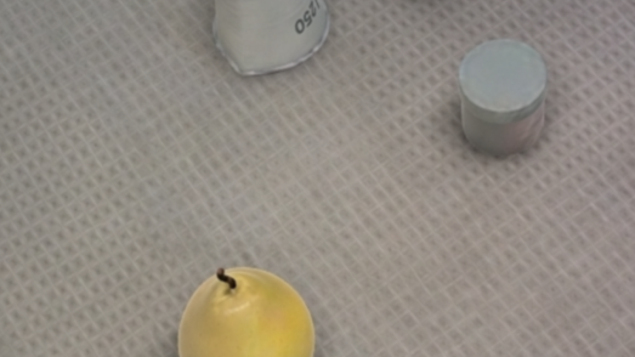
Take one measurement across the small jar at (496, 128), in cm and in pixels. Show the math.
Physical size ≈ 4.7 cm
Edges: (463, 128), (542, 128)
Apparent size = 542 - 463 = 79 px
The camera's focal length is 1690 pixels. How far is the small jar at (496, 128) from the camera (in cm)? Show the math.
Depth = focal length × physical size / apparent size = 1690 × 4.7 / 79 = 100.5 cm
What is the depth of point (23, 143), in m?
1.06
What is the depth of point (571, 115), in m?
1.02
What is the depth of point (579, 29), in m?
1.05
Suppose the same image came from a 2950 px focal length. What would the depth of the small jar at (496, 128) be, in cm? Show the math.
Depth = focal length × physical size / apparent size = 2950 × 4.7 / 79 = 175.5 cm
